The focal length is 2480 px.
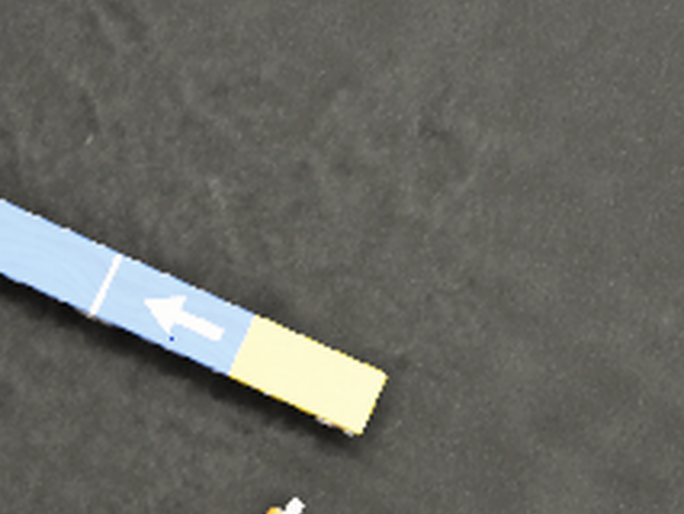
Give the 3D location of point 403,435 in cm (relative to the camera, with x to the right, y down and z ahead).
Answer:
(2.4, 7.1, 99.3)

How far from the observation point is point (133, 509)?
3.214ft

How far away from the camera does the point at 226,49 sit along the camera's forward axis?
1013mm

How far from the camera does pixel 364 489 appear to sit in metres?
0.988

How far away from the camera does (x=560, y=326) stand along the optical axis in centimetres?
100.5

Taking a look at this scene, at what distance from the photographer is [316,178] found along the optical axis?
3.304 ft

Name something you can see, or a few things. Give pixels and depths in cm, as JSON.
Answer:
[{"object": "plank", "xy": [46, 258], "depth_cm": 97.5}]

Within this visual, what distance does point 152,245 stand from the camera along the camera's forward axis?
0.997 meters

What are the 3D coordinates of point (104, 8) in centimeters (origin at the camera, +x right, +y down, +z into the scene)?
(-9.6, -10.0, 101.1)

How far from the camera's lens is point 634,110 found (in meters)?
1.022

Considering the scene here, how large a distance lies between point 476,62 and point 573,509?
7.35 inches

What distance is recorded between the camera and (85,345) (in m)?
0.989
